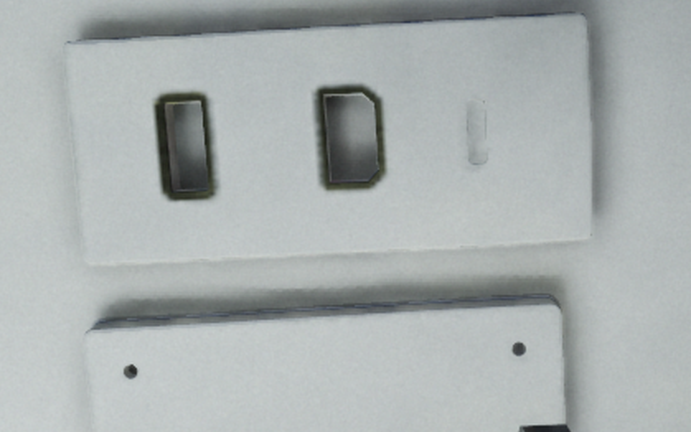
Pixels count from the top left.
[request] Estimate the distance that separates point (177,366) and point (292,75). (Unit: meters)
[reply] Best guess: 0.072 meters.
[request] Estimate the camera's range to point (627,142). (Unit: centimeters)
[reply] The camera is 23.6 centimeters from point (627,142).
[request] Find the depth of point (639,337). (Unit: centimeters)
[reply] Somewhere near 24.0 centimeters.
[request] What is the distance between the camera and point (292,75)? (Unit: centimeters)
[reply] About 22.8 centimeters from the camera.
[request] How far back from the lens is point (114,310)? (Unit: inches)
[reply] 9.6 inches, roughly.
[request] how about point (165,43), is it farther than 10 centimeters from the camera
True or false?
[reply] true
